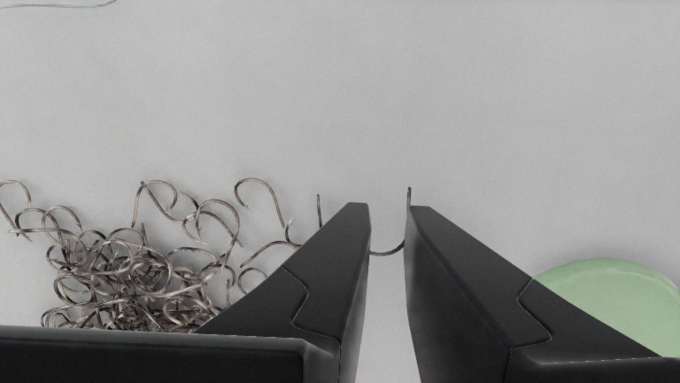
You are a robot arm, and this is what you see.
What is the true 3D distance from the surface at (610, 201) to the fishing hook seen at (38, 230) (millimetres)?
around 144 mm
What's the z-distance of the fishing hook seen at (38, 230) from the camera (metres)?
around 0.137 m
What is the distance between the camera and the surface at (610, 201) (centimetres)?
around 13.7 cm
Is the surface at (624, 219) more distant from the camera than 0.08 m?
yes
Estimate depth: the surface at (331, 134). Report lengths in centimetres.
around 13.1 cm
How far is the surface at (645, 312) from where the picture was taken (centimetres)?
around 14.9 cm
